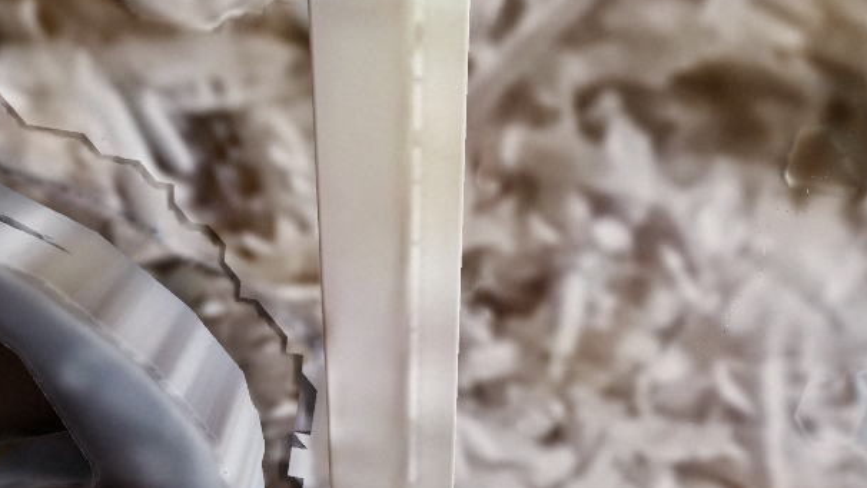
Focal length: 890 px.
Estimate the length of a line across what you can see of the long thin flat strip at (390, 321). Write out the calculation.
Real size ≈ 1.4 cm
Edges: (321, 321), (458, 321)
Size in the image = 458 - 321 = 137 px
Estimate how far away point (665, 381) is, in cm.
15.2
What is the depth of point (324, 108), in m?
0.081
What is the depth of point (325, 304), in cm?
8.7
